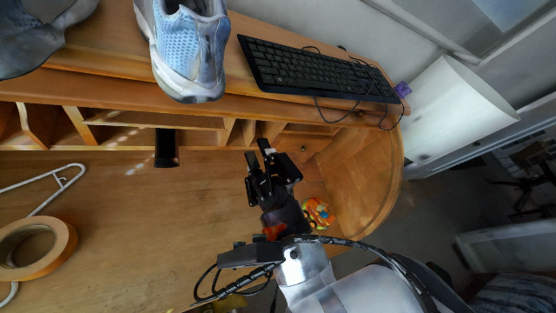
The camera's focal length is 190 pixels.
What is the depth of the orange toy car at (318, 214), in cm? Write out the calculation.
Actual span ~ 12.3 cm
Edges: (308, 198), (327, 227)
Span in the image = sqrt((327 - 308)**2 + (227 - 198)**2) = 35 px
Depth = focal length * actual span / span in the image = 190 * 12.3 / 35 = 66.8 cm
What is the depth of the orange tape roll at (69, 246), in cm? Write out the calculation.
Actual span ~ 12.0 cm
Edges: (39, 215), (39, 277)
Span in the image = 277 - 215 = 62 px
Depth = focal length * actual span / span in the image = 190 * 12.0 / 62 = 36.8 cm
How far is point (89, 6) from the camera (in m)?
0.238
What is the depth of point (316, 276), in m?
0.255
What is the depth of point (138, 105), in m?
0.274
